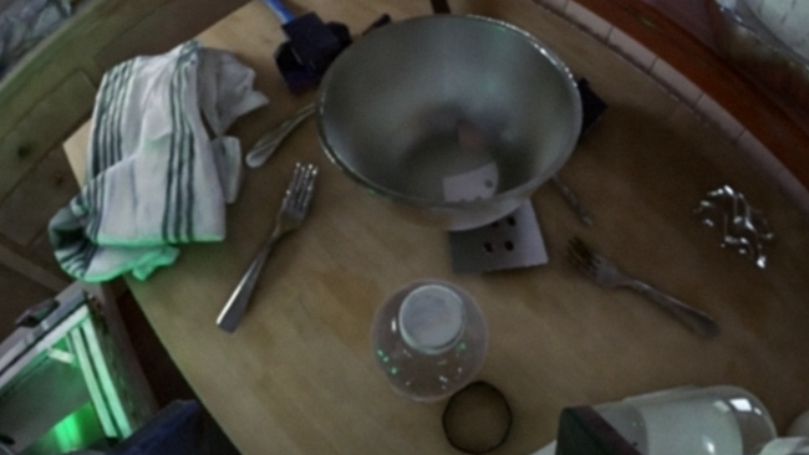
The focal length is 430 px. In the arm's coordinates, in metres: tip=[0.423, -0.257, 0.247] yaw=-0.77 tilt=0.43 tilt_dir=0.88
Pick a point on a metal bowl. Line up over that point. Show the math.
Metal bowl: pixel (406, 67)
Where the gripper would land: (403, 419)
Gap right in the image ≈ 0.005 m
Gap up in the image ≈ 0.327 m
Image right, in the arm's axes = (cos(yaw), sin(yaw)) = (cos(-0.77), sin(-0.77)) = (0.718, -0.696)
Image up, in the arm's axes = (-sin(yaw), cos(yaw)) = (0.696, 0.718)
Move = gap right * image right + gap up * image up = 0.005 * (0.718, -0.696) + 0.327 * (0.696, 0.718) = (0.231, 0.231) m
Goal = tip + move = (0.423, -0.257) + (0.231, 0.231) = (0.654, -0.026) m
Length of the move = sqrt(0.231^2 + 0.231^2) = 0.327 m
Lined up already (within 0.02 m)? 0.327 >= 0.02, so no
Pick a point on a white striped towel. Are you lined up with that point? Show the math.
White striped towel: pixel (156, 106)
Where the gripper would land: (403, 419)
Gap right in the image ≈ -0.266 m
Gap up in the image ≈ 0.297 m
Image right, in the arm's axes = (cos(yaw), sin(yaw)) = (cos(-0.77), sin(-0.77)) = (0.718, -0.696)
Image up, in the arm's axes = (-sin(yaw), cos(yaw)) = (0.696, 0.718)
Move = gap right * image right + gap up * image up = -0.266 * (0.718, -0.696) + 0.297 * (0.696, 0.718) = (0.016, 0.398) m
Goal = tip + move = (0.423, -0.257) + (0.016, 0.398) = (0.439, 0.141) m
Length of the move = sqrt(0.016^2 + 0.398^2) = 0.398 m
Lined up (within 0.02 m)? 0.398 >= 0.02, so no
